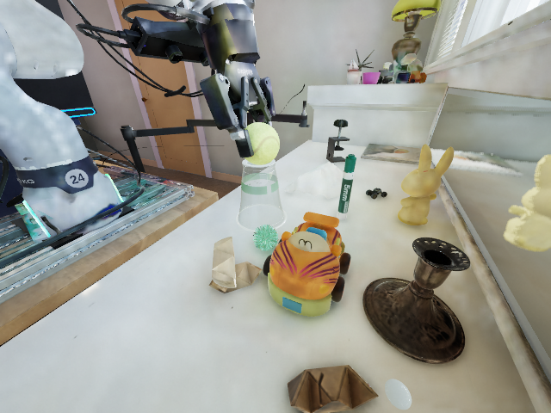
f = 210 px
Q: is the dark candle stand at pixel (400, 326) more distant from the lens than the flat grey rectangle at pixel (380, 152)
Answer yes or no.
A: No
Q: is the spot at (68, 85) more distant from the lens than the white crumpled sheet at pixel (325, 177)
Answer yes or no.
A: Yes
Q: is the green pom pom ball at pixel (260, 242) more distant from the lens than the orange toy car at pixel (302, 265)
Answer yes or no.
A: Yes
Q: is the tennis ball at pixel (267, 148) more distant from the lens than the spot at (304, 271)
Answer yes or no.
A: Yes
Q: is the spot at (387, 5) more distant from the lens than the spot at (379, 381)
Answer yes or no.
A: Yes
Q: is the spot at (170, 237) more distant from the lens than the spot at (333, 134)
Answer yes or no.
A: No
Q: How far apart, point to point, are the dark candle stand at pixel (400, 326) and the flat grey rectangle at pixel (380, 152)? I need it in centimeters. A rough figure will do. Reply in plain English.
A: Around 63 cm.
